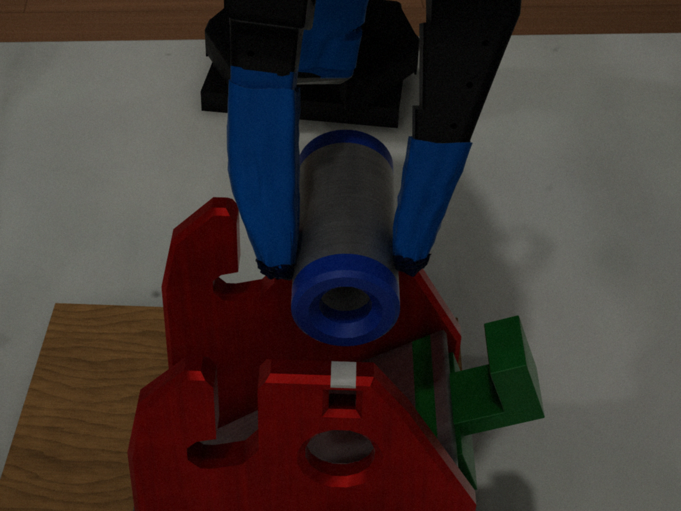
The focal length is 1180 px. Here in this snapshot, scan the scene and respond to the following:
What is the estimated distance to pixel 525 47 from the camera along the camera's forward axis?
25.99 inches

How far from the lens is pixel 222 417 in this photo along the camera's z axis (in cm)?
38.2

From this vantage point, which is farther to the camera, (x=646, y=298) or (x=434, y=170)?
(x=646, y=298)

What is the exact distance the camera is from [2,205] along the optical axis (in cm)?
53.5

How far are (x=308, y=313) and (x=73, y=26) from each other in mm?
1994

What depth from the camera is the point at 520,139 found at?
1.930ft

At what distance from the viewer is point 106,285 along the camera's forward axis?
495mm

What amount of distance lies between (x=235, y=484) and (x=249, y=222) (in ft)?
0.233

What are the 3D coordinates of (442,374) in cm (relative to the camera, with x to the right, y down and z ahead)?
(2.9, 3.4, 34.0)

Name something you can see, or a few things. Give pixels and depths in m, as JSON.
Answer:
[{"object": "idler", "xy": [360, 196], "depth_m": 0.293}]

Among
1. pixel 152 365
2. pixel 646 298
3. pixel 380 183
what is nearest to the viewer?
pixel 380 183

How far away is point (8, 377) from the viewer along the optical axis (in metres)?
0.452

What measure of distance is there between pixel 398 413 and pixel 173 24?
1980 millimetres

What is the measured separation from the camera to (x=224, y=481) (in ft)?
0.996

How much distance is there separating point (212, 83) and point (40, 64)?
10.1cm

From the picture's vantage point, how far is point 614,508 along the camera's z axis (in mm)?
412

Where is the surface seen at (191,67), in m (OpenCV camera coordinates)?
(-0.080, -0.100, 0.633)

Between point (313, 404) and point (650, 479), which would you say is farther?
point (650, 479)
